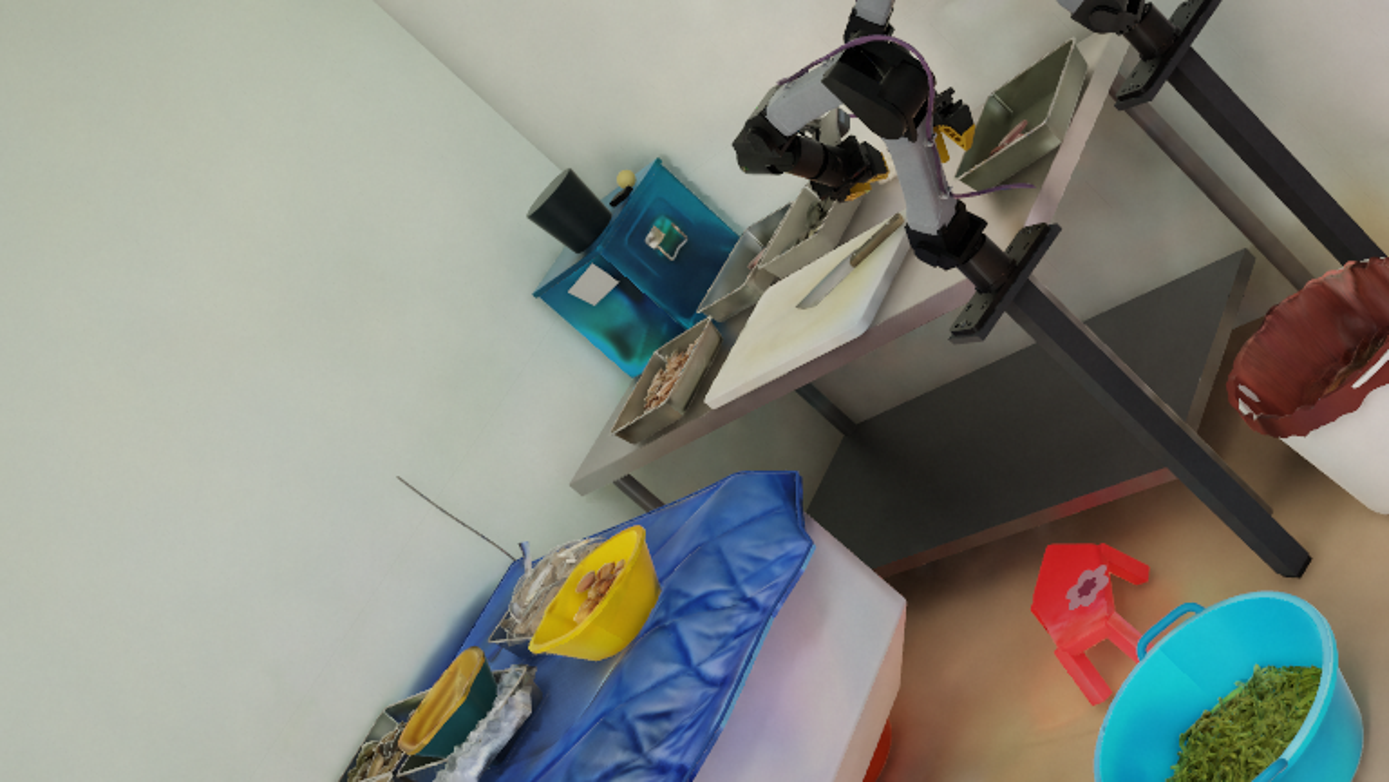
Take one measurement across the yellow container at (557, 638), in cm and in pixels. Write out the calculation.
Actual size ≈ 20.7 cm
Edge pixels: (567, 655), (645, 545)
Size in the image = √((645 - 567)² + (655 - 545)²) = 135 px
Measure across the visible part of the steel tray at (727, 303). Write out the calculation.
Actual size ≈ 28.7 cm
Edge pixels: (718, 322), (791, 200)
Size in the image = √((791 - 718)² + (322 - 200)²) = 142 px
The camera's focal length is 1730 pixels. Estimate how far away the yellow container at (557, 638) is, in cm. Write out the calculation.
Distance from the camera = focal length · actual size / size in the image = 1730 · 20.7 / 135 = 265.3 cm
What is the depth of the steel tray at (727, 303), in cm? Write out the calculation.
Distance from the camera = focal length · actual size / size in the image = 1730 · 28.7 / 142 = 349.7 cm
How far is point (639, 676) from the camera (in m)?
2.512
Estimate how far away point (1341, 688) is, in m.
2.241
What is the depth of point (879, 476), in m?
3.645
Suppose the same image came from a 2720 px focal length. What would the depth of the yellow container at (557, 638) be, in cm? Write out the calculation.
Distance from the camera = focal length · actual size / size in the image = 2720 · 20.7 / 135 = 417.1 cm
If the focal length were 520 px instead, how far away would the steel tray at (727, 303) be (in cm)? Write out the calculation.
Distance from the camera = focal length · actual size / size in the image = 520 · 28.7 / 142 = 105.1 cm
